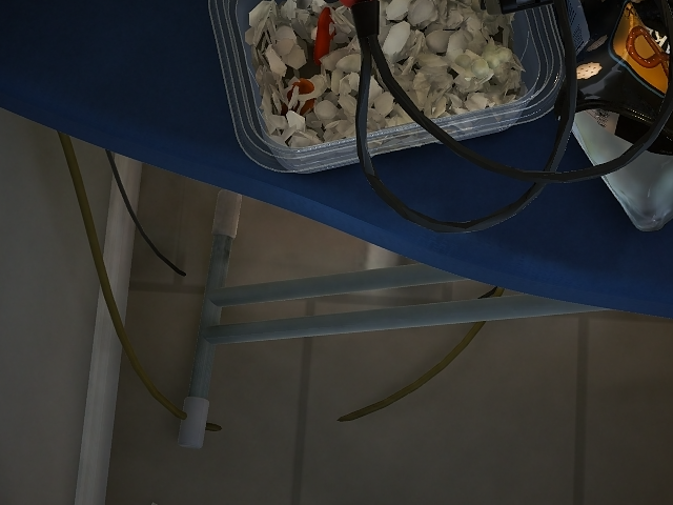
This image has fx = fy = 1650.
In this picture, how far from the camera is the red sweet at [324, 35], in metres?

0.96 m

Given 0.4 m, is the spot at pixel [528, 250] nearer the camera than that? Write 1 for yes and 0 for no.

0

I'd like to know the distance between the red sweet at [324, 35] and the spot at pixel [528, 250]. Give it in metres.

0.17 m

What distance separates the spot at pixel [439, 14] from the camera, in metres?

0.96 m

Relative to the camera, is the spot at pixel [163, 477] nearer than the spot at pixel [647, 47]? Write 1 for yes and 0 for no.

0

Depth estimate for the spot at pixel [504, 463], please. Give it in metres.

1.83 m

